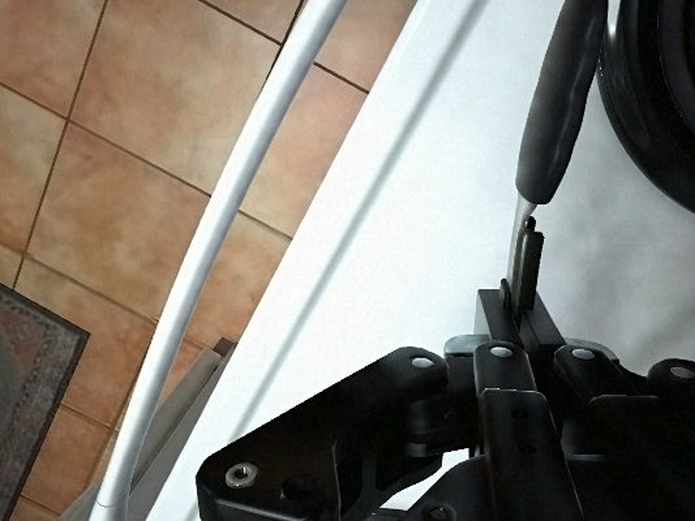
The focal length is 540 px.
Between the utensil near (539, 175) and point (331, 410), what's the distance in metres? Answer in JSON.

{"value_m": 0.072}

Where along the depth axis is point (339, 265), counting from the camera in metres? Answer in JSON.

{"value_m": 0.258}

Depth of the utensil near (539, 175) from the viewer in metres? Answer in JSON.

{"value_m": 0.126}

When you look at this photo, can you tell me which of the two, the oven door near (223, 214) or point (372, 263), is positioned farther away from the camera that took it? Answer in JSON.

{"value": "oven door near (223, 214)"}

